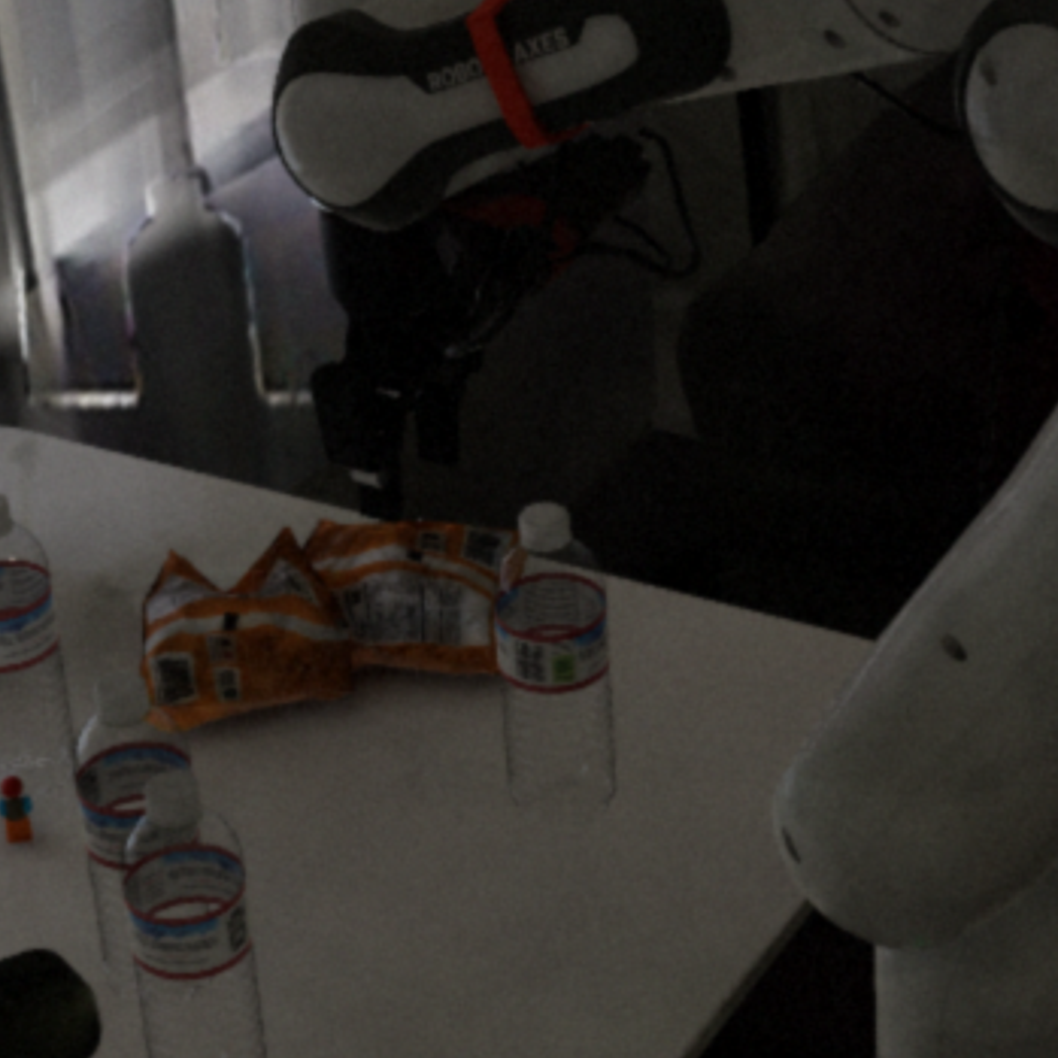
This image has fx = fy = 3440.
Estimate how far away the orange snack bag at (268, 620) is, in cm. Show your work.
True size ≈ 12.9 cm
Edge pixels: (143, 647), (338, 606)
Apparent size = sqrt((338 - 143)^2 + (647 - 606)^2) = 199 px
Depth = focal length * true size / apparent size = 3440 * 12.9 / 199 = 223.0 cm
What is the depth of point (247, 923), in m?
1.756
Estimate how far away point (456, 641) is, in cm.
213.6
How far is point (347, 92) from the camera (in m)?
1.501
